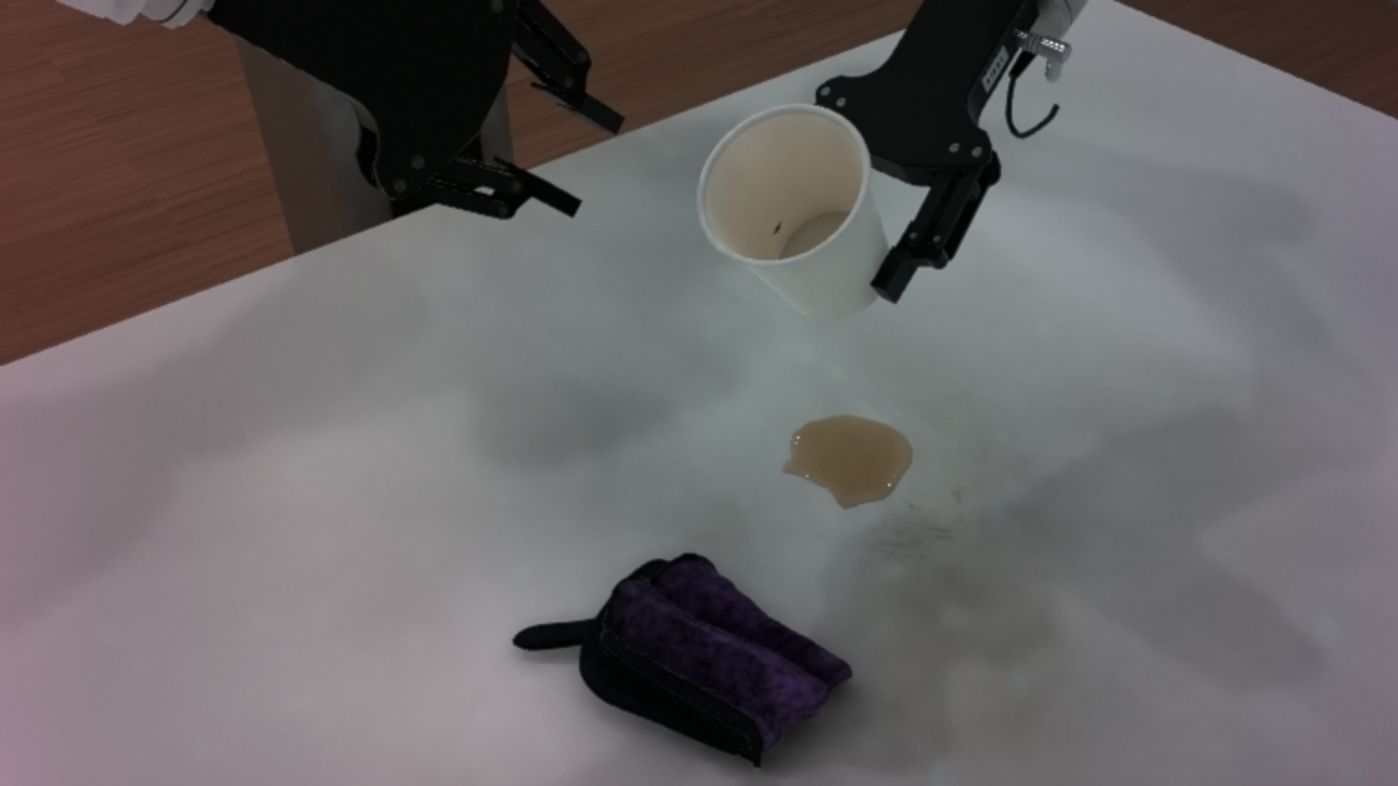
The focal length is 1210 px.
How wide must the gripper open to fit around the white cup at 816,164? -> around 6.9 centimetres
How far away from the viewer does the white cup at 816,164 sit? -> around 52.0 centimetres
